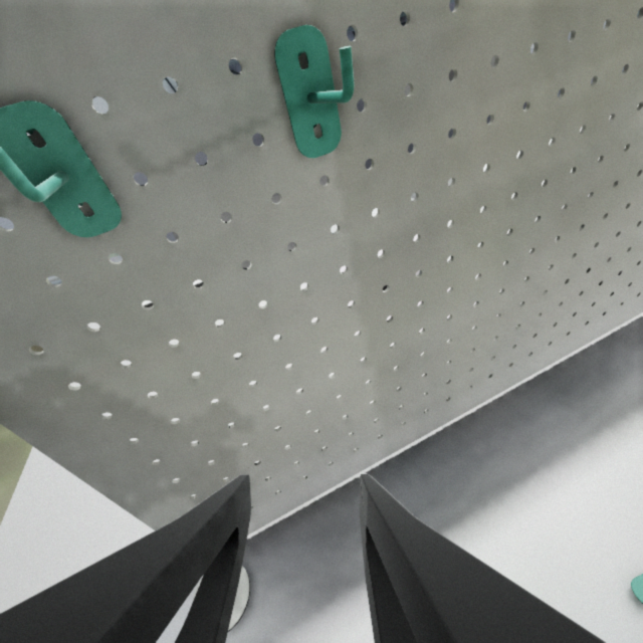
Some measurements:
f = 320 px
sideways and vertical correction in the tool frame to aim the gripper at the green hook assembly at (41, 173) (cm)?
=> Left by 9.7 centimetres; up by 10.3 centimetres.
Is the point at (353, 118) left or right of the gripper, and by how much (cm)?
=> Right by 2.0 centimetres.
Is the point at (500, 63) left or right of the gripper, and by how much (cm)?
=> Right by 9.8 centimetres.
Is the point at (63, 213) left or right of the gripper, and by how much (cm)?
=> Left by 9.6 centimetres.
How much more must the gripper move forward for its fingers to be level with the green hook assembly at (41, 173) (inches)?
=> 1.5 inches.
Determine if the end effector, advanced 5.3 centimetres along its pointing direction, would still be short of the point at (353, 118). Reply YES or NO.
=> YES.
